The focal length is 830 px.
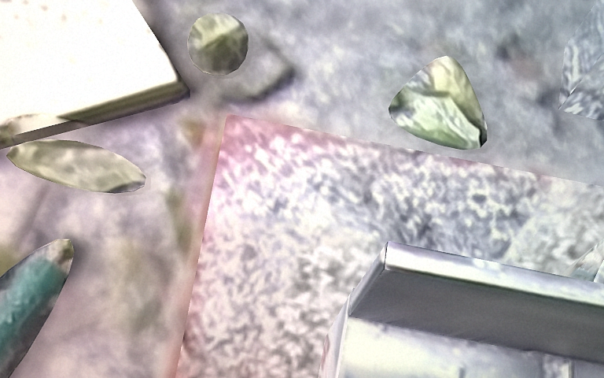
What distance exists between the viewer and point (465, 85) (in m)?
0.520

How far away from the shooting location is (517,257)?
0.472 metres

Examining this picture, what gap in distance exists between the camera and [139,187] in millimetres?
471

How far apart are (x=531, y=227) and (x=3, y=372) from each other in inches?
11.68

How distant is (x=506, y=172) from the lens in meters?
0.494

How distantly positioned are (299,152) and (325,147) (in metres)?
0.016

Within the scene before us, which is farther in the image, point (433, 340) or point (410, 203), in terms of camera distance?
point (410, 203)

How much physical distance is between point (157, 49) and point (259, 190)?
10.9 cm

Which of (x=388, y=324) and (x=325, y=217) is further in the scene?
(x=325, y=217)

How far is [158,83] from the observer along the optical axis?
48.9 cm

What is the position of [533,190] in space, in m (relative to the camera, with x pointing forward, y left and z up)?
(0.491, -0.137, -0.001)

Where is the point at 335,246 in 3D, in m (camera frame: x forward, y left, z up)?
(0.462, -0.019, -0.032)

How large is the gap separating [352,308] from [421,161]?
6.41 inches

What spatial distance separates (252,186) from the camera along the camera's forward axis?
0.472 meters

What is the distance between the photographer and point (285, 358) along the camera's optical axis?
1.423 feet

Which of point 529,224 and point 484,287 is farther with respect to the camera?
point 529,224

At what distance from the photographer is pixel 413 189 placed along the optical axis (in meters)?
0.482
